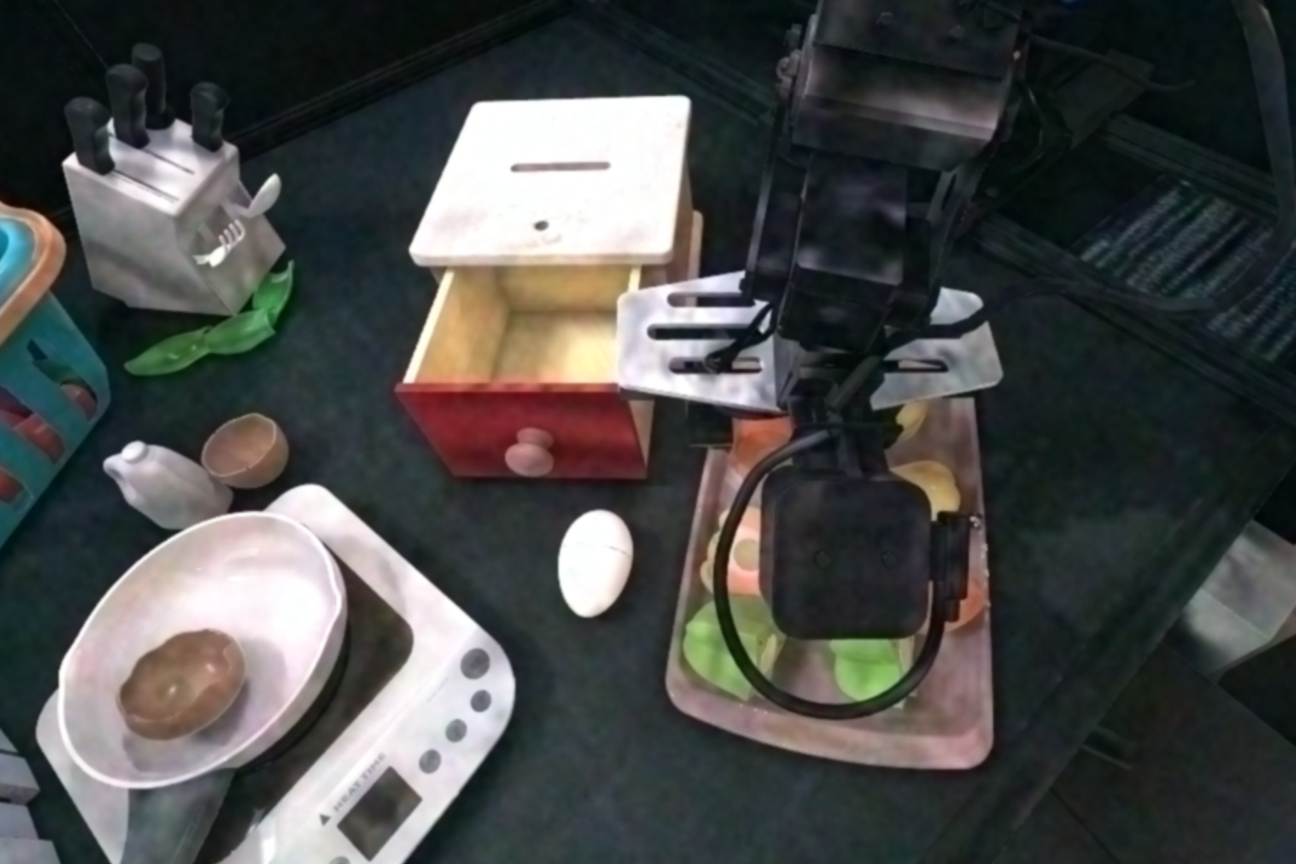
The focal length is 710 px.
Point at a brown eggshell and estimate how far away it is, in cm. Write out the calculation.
Pixel: (250, 462)
Edge pixels: (221, 426), (274, 479)
Size in the image = sqrt((274 - 221)^2 + (479 - 426)^2) = 75 px
True size ≈ 4.5 cm
Distance from the camera = focal length * true size / size in the image = 710 * 4.5 / 75 = 42.6 cm
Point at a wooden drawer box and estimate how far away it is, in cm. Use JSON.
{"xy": [515, 343], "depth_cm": 46.9}
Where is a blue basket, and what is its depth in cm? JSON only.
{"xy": [16, 257], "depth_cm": 38.4}
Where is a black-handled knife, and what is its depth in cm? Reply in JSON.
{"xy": [128, 79], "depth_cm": 40.7}
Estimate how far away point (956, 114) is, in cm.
16.1
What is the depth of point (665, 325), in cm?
27.4
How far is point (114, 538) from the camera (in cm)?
41.9
